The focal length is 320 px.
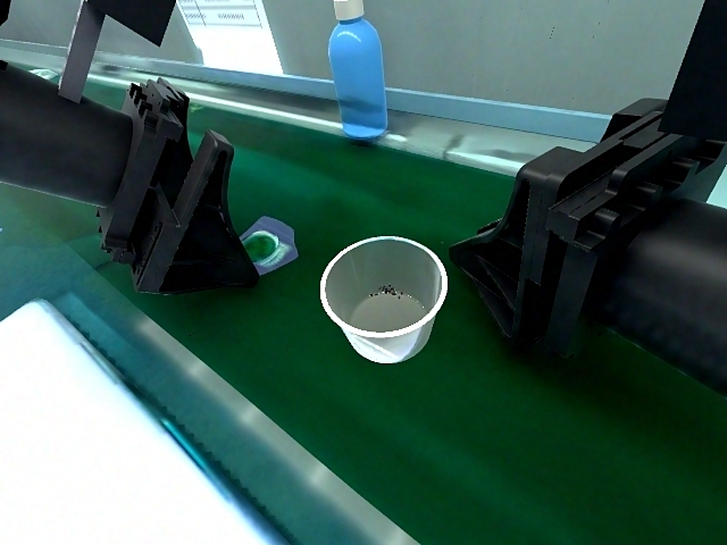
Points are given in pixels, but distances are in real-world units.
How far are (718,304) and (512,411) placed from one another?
109 millimetres

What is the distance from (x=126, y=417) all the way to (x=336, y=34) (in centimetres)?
35.2

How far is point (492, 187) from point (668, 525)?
25.0 centimetres

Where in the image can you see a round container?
(350,279)

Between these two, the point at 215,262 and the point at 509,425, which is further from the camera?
the point at 215,262

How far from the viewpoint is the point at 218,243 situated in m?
0.214

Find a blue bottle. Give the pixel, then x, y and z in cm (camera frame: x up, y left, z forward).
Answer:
(358,65), at (20.3, 0.5, 31.3)

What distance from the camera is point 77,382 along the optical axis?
203 mm

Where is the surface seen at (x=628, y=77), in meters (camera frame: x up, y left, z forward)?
(0.163, -0.222, 0.268)

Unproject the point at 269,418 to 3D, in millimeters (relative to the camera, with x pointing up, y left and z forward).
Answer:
(-88, 56, 192)

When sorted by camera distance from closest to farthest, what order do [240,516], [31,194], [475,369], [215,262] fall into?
[240,516] < [475,369] < [215,262] < [31,194]

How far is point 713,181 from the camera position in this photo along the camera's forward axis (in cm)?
12.4

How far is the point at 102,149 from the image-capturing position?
166mm

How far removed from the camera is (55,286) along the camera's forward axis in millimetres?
295

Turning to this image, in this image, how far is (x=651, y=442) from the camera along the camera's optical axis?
0.523 feet

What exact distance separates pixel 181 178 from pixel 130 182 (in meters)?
0.090

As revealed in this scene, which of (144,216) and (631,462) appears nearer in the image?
(631,462)

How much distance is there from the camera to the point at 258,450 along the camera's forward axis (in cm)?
18.2

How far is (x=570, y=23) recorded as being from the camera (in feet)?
0.871
